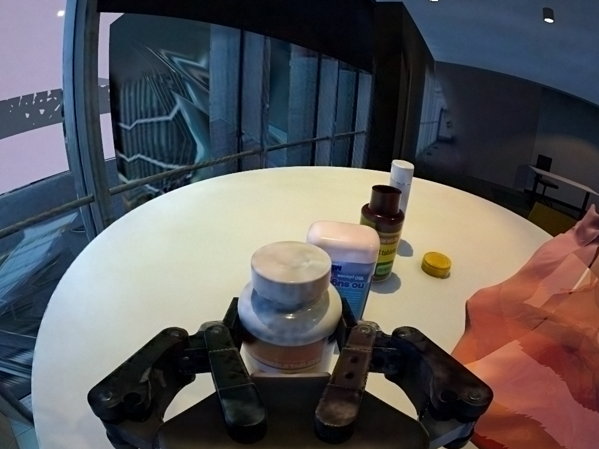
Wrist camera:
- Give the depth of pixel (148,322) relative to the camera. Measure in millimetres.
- Approximately 225 millimetres.
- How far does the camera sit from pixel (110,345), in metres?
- The camera is 0.190 metres from pixel (110,345).
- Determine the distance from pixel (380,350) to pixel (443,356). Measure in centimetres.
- Roughly 3.0 centimetres in a straight line.
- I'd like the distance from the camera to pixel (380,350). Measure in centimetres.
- That's 11.1 centimetres.
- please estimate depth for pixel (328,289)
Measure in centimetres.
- Close to 14.2 centimetres.
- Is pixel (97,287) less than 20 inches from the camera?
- Yes.
